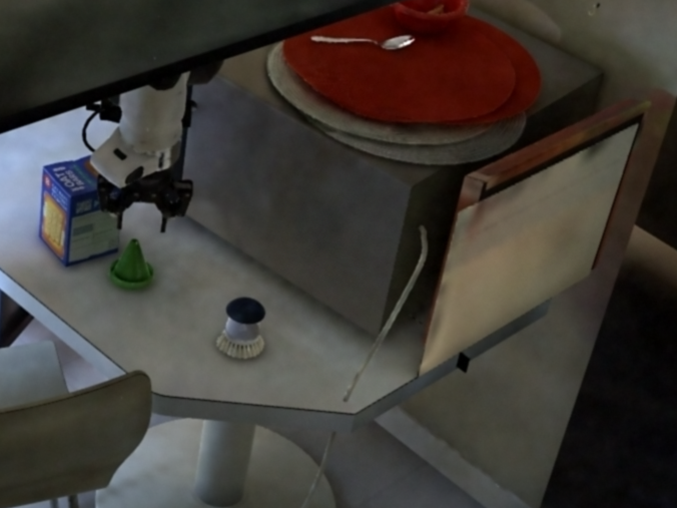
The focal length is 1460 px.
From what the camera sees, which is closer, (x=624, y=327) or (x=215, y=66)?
(x=215, y=66)

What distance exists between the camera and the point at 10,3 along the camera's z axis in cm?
150.2

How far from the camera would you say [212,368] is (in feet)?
7.083

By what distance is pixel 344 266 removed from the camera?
7.291ft

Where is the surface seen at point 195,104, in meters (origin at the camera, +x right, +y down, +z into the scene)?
(-0.215, -0.225, 2.201)

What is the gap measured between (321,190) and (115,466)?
0.510 meters

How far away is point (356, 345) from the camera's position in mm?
2253

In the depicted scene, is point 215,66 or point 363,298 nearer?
point 215,66

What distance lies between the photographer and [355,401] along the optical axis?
215.1 cm

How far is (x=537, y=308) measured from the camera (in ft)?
7.921

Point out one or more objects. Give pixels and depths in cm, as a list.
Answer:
- dish scrub brush [240, 315]: 214.7 cm
- rectangular panel [496, 248]: 217.8 cm
- grey place mat [510, 134]: 222.1 cm

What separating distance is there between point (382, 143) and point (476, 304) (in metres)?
0.293

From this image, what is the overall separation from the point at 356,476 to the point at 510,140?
107.7cm

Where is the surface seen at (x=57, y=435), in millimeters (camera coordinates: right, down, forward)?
(-379, 244, 1986)

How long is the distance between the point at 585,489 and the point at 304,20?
1815 millimetres

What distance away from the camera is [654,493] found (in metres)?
3.145

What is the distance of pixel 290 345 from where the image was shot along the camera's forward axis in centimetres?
222.9

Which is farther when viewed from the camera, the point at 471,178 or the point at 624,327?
the point at 624,327
